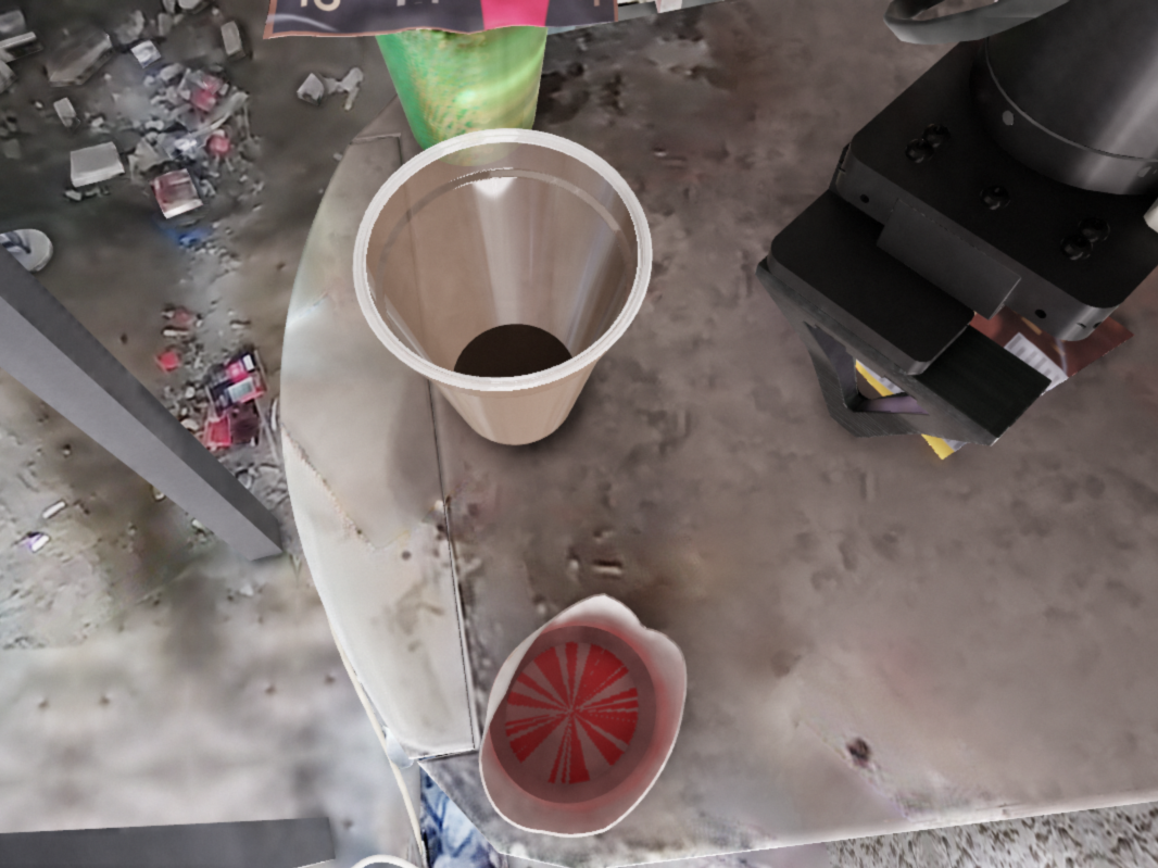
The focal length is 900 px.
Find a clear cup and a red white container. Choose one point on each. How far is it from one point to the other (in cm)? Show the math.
Clear cup: at (464, 249), depth ≈ 26.8 cm
Red white container: at (592, 762), depth ≈ 26.4 cm
Offset across the image ≈ 15.5 cm
Depth offset = 26.8 − 26.4 = 0.4 cm
Straight-line distance = √(offset across the image² + depth offset²) = √(15.5² + 0.4²) = 15.5 cm
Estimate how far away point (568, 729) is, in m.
0.268
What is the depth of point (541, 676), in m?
0.274
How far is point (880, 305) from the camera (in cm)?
20.9
